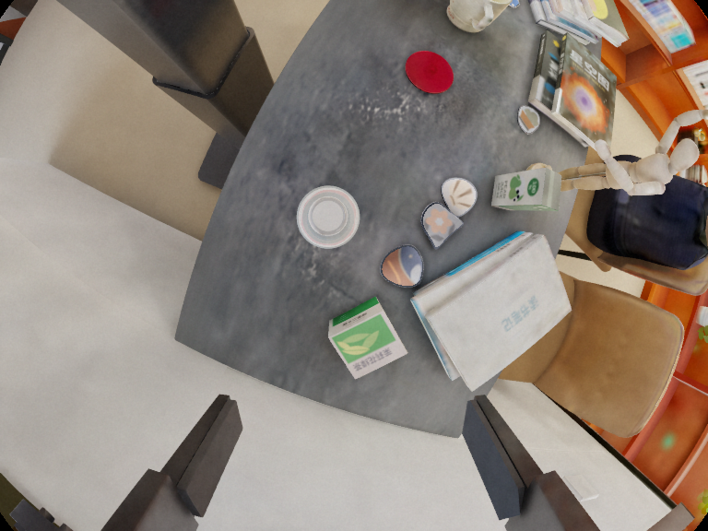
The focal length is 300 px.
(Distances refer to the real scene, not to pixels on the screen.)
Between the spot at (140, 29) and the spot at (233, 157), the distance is 934 millimeters.
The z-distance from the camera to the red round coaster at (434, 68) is 415 millimeters.
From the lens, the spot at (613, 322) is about 662 millimeters away.
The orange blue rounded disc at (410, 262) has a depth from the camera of 457 millimeters.
